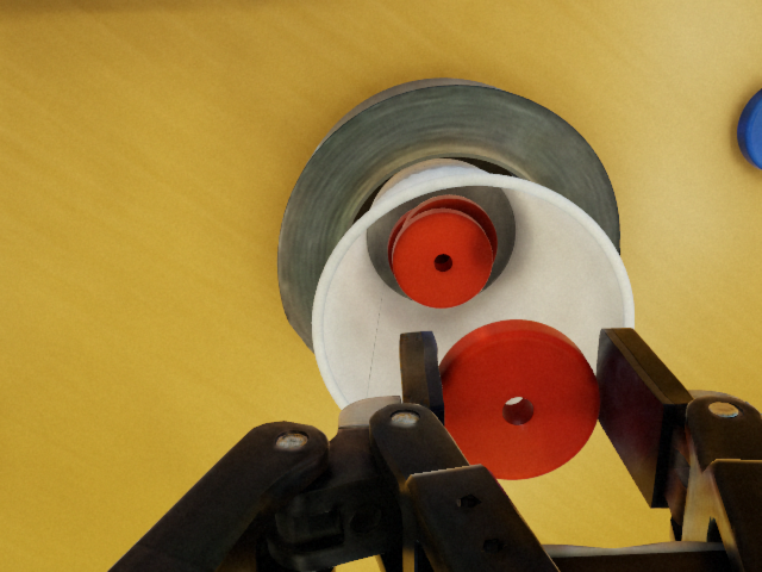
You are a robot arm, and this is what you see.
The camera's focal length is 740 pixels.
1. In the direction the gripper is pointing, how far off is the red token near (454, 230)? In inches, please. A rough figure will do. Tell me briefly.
Approx. 4in.
